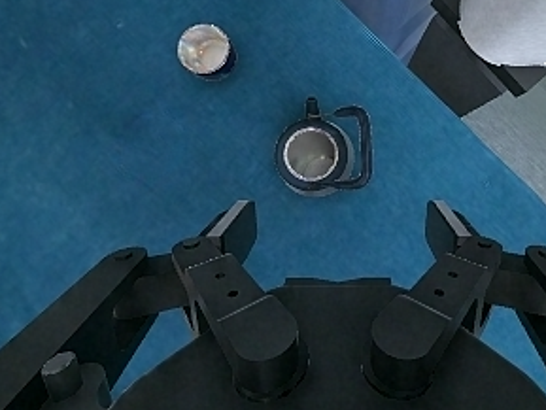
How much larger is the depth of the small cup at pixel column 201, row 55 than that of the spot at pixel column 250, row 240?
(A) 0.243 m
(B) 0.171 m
(A) 0.243 m
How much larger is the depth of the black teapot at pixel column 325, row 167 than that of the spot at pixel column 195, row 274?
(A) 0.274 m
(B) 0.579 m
(A) 0.274 m
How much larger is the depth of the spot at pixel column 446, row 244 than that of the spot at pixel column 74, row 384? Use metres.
0.026 m.
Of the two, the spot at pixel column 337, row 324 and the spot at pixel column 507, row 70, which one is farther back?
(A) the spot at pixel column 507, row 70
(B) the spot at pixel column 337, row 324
(A) the spot at pixel column 507, row 70
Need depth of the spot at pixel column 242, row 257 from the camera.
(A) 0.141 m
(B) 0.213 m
(A) 0.141 m
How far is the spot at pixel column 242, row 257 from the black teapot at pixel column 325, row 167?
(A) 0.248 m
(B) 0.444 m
(A) 0.248 m
